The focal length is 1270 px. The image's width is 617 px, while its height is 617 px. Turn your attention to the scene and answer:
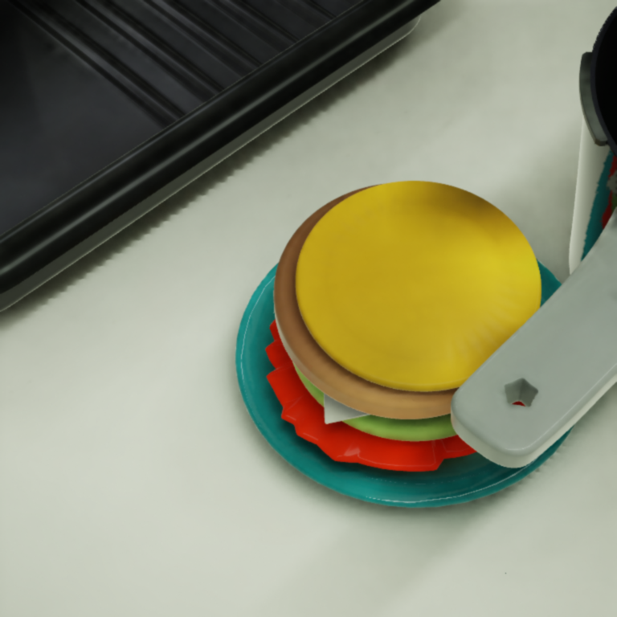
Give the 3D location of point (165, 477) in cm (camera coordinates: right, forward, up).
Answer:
(-3.9, 35.1, -4.7)

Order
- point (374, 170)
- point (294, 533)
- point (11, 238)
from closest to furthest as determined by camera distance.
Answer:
point (294, 533), point (11, 238), point (374, 170)

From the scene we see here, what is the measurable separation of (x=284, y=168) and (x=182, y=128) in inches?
1.79

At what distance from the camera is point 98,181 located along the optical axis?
1.228 feet

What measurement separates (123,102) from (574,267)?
0.17 meters

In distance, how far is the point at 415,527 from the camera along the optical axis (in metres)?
0.34

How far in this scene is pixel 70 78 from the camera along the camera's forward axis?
44.6cm

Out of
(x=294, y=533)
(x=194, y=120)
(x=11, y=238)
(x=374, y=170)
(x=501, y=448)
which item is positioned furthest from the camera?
(x=374, y=170)

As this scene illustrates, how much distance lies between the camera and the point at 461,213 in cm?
33.5

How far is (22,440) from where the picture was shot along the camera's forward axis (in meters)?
0.36

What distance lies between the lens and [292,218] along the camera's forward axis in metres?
0.41

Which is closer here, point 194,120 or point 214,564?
point 214,564

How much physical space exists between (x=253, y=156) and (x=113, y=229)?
5.6 cm

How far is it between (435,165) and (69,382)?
5.45 inches

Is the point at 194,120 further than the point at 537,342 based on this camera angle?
Yes

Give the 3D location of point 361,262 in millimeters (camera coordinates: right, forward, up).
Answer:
(14, 326, 12)

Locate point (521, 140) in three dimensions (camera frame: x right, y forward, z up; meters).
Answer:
(0.071, 0.422, 0.056)

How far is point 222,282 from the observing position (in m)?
0.39

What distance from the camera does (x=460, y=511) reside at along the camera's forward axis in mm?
341

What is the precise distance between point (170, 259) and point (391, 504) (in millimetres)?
114

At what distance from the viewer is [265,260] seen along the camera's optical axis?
396 millimetres

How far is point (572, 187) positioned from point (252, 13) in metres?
0.14
